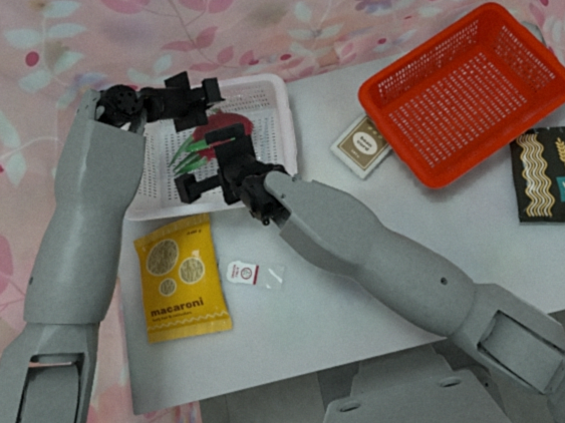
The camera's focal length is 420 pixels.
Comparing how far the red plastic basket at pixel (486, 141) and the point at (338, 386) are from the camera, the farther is the point at (338, 386).
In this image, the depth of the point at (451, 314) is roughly 568 mm.
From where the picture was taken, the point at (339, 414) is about 508 mm away.
